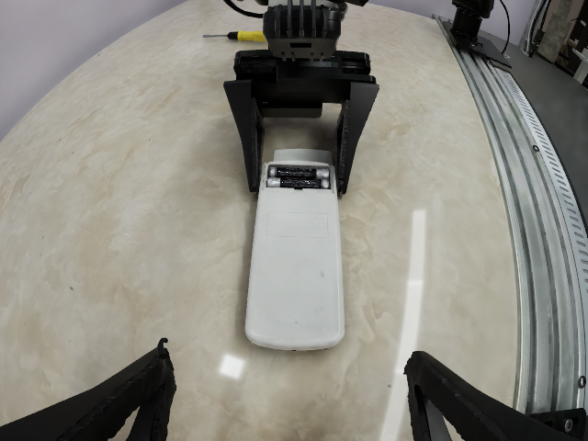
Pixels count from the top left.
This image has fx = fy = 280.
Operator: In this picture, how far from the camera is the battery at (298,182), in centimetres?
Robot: Somewhere near 19.5 cm.
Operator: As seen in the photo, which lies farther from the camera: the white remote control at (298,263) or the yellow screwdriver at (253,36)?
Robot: The yellow screwdriver, by depth.
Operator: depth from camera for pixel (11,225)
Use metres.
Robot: I'd say 0.190 m.
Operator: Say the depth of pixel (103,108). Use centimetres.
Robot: 28.8 cm, roughly.
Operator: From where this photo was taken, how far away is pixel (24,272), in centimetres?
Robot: Around 16.4 cm.
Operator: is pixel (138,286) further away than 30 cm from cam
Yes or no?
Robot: no
